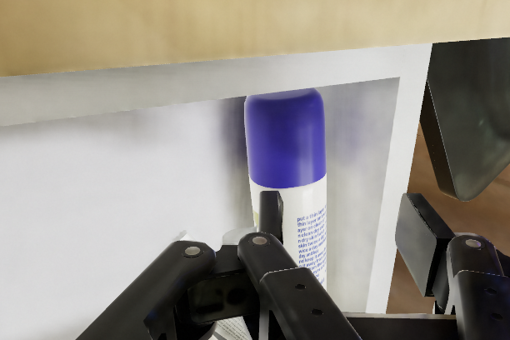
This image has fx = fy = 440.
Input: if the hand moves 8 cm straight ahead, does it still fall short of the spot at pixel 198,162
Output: Nope
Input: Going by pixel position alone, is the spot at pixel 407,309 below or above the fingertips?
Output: Below
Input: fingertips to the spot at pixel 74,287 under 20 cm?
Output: Yep
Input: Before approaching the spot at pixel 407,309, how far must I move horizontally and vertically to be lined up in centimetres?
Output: Right 8.1 cm / down 13.6 cm
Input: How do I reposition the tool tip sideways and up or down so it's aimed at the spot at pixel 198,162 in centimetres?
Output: Left 5.9 cm / up 0.5 cm
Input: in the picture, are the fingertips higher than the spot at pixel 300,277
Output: Yep
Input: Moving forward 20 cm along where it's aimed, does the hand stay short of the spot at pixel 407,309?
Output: Nope
